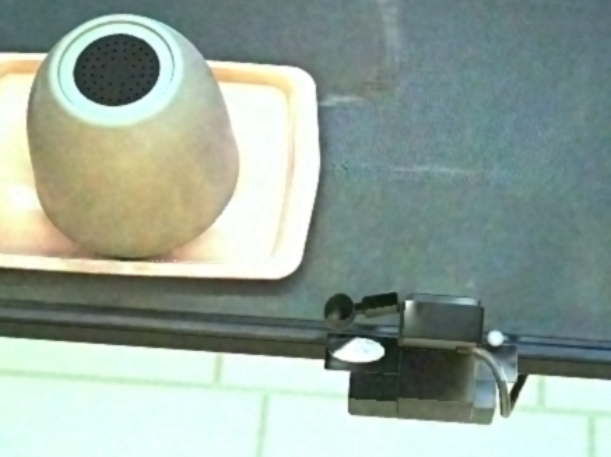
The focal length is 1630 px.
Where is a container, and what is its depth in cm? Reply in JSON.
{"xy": [132, 182], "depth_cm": 91.0}
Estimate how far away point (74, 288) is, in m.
0.961
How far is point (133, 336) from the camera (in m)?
0.957
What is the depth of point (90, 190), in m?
0.916
